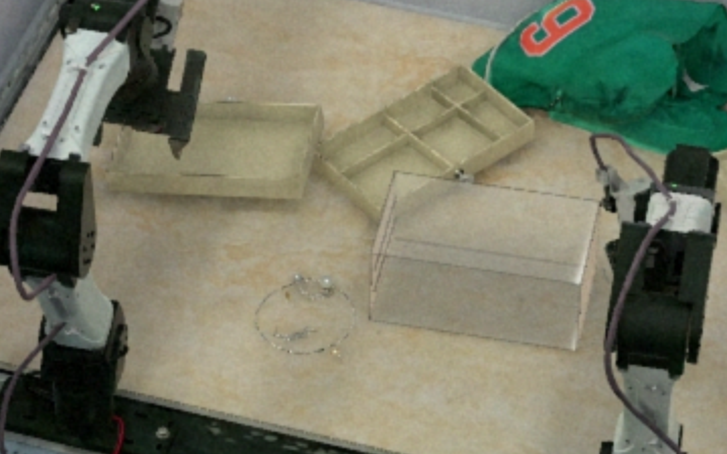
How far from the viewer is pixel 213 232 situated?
409.6 centimetres

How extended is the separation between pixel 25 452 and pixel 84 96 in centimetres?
46.5

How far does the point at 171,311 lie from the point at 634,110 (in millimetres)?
595

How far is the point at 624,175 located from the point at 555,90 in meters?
0.129

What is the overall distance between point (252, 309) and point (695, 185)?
0.558 m

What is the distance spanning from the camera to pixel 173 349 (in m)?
3.958

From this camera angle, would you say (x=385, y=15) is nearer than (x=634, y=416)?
No

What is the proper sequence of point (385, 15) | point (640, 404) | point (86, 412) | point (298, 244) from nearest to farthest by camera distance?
point (640, 404) < point (86, 412) < point (298, 244) < point (385, 15)

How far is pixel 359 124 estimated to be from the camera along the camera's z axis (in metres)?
4.185

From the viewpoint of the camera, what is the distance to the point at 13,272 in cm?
346.4

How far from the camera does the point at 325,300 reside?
401.6 centimetres

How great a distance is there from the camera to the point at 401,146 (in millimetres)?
4185

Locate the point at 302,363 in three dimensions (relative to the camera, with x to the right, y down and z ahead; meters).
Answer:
(-0.066, 0.149, 3.944)

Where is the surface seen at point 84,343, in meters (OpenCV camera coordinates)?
(-0.290, 0.121, 3.752)

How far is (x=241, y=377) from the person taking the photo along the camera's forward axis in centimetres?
392.7

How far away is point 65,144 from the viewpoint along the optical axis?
3534mm

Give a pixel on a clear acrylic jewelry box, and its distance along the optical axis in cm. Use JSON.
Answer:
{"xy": [472, 264], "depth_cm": 391.0}
